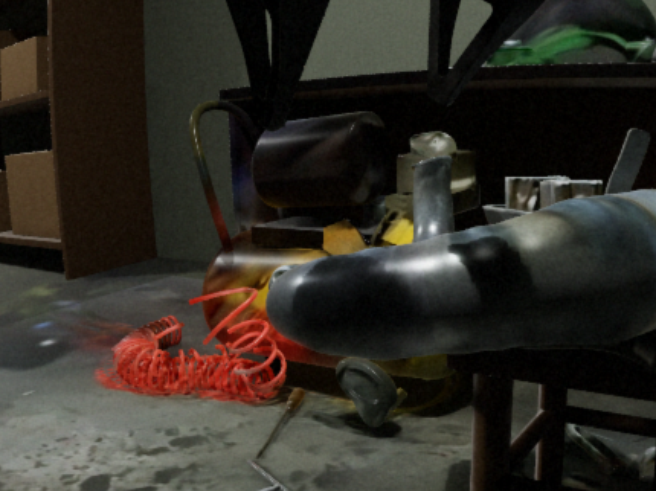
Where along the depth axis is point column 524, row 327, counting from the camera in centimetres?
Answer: 35.1 centimetres
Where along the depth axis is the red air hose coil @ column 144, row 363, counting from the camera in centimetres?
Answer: 121.0 centimetres
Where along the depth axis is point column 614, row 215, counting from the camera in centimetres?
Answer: 36.7 centimetres
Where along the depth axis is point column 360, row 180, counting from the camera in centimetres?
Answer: 104.6 centimetres
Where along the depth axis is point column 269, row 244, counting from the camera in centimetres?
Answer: 116.3 centimetres
